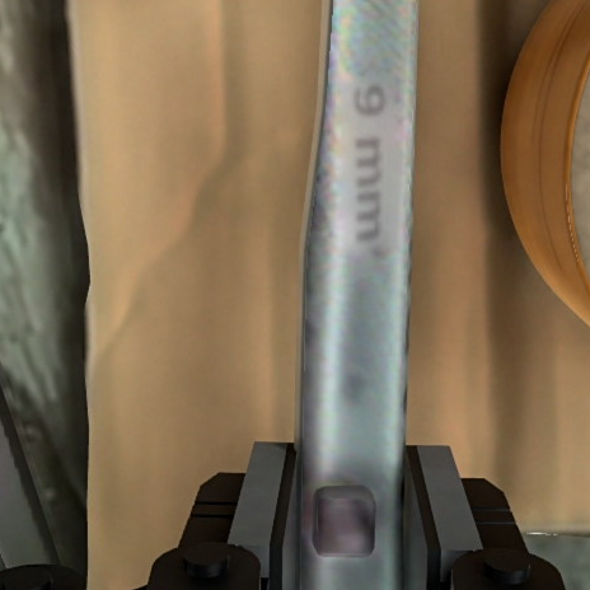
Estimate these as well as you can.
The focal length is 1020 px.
Measure how far the orange tape roll at pixel (x=552, y=71) and the spot at pixel (x=225, y=567) are from each other. Give it in mm. Answer: About 80 mm.
Find the distance between the spot at pixel (x=307, y=200) and the camera. Give it in mm. Answer: About 144 mm.
What is the direct line distance between the spot at pixel (x=360, y=577) and the spot at pixel (x=532, y=47)? Give it in mm. Answer: About 86 mm.
How far is the spot at pixel (x=401, y=421) from me, looking through this camera? Give it in mm. Answer: About 148 mm.
From where the camera sits, does the spot at pixel (x=532, y=47) lie nearer than the spot at pixel (x=225, y=567)? Answer: No.
So how much further back is the spot at pixel (x=529, y=420) than the spot at pixel (x=360, y=577), then? Give it in mm. Answer: About 36 mm.
